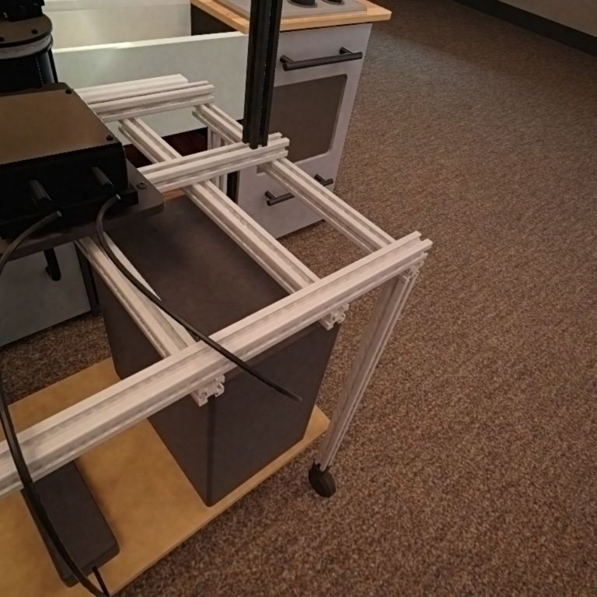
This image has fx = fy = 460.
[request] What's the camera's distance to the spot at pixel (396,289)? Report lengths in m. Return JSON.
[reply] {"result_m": 0.439}
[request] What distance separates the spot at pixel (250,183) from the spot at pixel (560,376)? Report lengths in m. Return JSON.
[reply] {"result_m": 0.816}
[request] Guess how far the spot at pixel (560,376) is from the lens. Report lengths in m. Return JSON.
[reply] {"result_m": 1.038}
